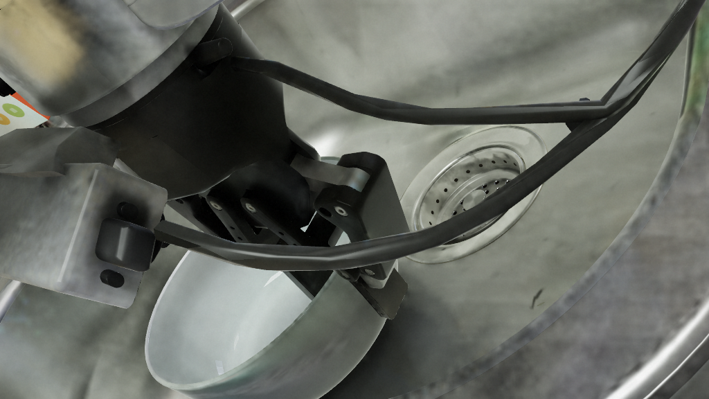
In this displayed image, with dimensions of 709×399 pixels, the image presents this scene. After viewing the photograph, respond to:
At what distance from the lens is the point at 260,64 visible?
0.727ft

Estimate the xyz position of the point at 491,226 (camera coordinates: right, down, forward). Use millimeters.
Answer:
(84, 16, 416)

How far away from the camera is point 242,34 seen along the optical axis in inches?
10.66

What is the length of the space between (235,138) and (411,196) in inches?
9.89

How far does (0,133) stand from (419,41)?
47.2cm

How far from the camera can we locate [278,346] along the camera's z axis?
0.349 meters

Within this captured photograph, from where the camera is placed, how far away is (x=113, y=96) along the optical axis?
9.16 inches

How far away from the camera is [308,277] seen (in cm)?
36.9

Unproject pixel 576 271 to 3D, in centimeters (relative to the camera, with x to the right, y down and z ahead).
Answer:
(11.3, 3.7, 34.6)

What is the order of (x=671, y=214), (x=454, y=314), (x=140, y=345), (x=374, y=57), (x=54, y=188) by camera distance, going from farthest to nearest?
(x=374, y=57) → (x=140, y=345) → (x=454, y=314) → (x=54, y=188) → (x=671, y=214)

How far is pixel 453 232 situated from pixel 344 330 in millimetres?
225

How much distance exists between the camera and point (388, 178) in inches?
10.90

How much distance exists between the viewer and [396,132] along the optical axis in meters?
0.550

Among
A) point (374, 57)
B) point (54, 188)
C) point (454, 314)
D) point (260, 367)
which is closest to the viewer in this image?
point (54, 188)

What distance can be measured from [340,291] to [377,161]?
112 millimetres

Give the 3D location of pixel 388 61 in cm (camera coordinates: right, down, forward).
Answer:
(2.7, -10.7, 52.9)

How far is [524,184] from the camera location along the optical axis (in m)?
0.158

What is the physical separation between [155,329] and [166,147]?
0.233 metres

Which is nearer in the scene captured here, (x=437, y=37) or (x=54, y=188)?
(x=54, y=188)

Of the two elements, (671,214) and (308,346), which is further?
(308,346)

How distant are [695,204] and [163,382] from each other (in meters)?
0.324

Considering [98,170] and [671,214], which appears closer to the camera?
[671,214]

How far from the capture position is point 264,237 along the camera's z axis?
339 mm
